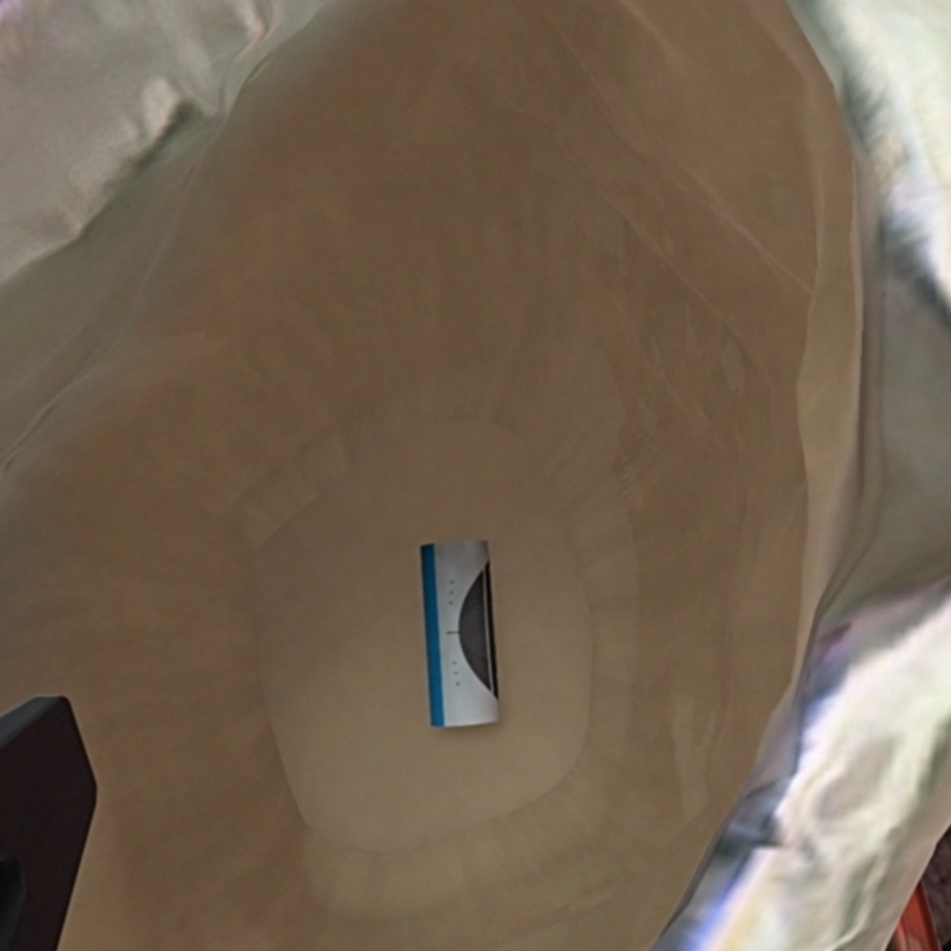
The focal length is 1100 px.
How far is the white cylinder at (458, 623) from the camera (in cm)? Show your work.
Real size ≈ 12.3 cm
Edge pixels: (454, 541), (465, 725)
Size in pixels = √((465 − 454)² + (725 − 541)²) = 184 px
Distance = focal length × real size ÷ size in pixels = 1100 × 12.3 ÷ 184 = 73.5 cm
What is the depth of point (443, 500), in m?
0.81
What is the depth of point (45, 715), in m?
0.10
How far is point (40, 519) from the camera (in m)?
0.43
